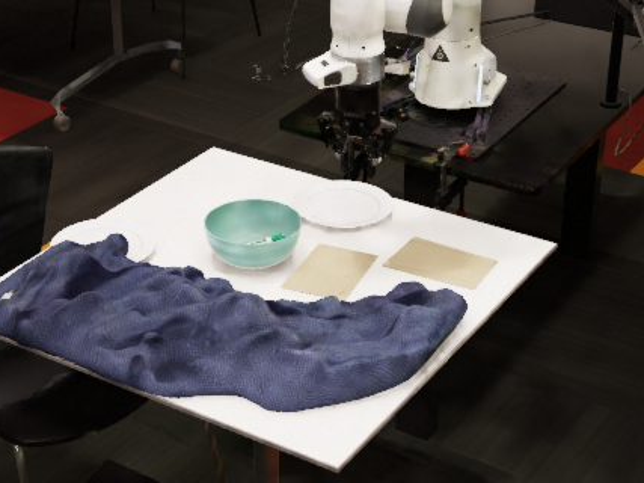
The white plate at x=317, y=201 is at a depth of 2.60 m.
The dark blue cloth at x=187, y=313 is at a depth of 2.12 m.
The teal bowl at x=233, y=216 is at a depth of 2.46 m.
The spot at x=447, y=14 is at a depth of 2.22 m.
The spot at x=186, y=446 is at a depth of 3.12 m.
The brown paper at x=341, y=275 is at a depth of 2.36 m.
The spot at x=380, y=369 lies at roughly 2.04 m from the camera.
